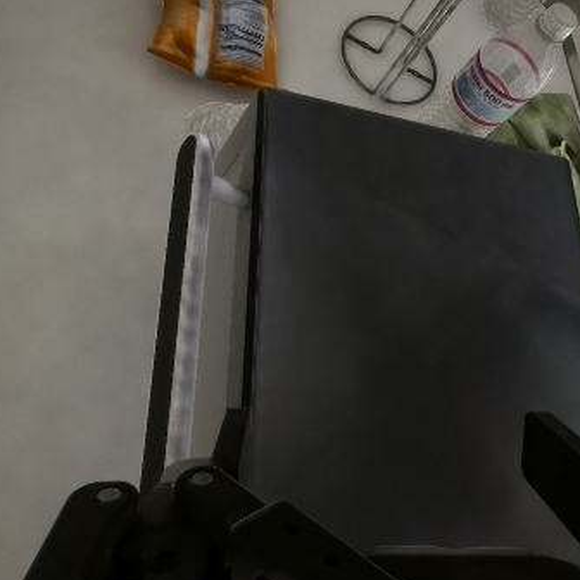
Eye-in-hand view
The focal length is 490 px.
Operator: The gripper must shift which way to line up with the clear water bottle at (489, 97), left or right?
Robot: right
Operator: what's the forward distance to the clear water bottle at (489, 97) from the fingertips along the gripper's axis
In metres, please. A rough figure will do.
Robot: 0.29 m
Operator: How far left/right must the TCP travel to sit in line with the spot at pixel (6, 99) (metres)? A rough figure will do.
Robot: 0.27 m left
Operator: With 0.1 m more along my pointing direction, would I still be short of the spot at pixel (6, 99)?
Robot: yes
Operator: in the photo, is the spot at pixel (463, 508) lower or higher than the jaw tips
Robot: lower
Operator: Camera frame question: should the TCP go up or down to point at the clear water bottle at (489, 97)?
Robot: up
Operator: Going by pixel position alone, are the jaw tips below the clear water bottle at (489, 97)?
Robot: yes
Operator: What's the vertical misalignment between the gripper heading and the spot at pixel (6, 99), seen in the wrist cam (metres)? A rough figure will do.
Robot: 0.16 m up
